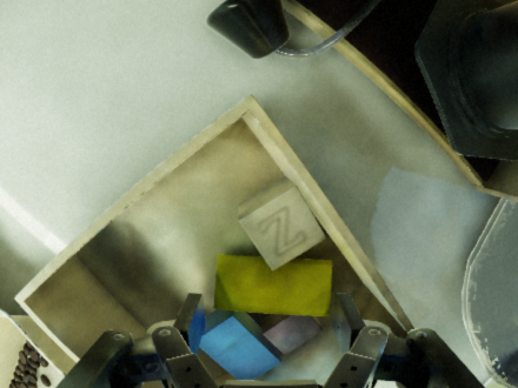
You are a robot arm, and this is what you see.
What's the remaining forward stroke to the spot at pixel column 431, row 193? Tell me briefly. 26 mm or so.
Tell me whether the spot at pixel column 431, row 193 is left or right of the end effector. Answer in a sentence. I'm going with right.
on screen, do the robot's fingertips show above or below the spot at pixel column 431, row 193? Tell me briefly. In the 2D image, the robot's fingertips are below the spot at pixel column 431, row 193.
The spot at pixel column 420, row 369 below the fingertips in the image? Yes.
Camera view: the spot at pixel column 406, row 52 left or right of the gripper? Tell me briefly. Right for the spot at pixel column 406, row 52.
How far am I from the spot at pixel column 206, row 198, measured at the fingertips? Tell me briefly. About 66 mm.
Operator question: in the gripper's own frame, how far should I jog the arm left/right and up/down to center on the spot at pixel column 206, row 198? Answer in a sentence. Move the gripper 32 mm left and 58 mm up.
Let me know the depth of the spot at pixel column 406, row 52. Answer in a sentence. The spot at pixel column 406, row 52 sits about 153 mm away.
